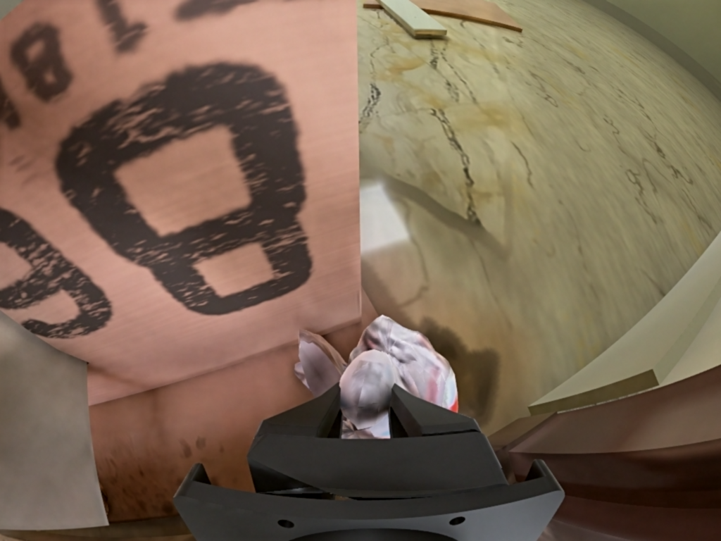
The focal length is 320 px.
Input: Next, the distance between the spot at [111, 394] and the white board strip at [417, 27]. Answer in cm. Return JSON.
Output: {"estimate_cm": 100.0}
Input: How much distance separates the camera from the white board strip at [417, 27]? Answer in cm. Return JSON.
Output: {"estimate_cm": 68.3}
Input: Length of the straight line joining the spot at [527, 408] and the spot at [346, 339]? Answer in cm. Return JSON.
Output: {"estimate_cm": 19.9}
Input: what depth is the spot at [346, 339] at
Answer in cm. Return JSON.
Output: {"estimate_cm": 29.1}
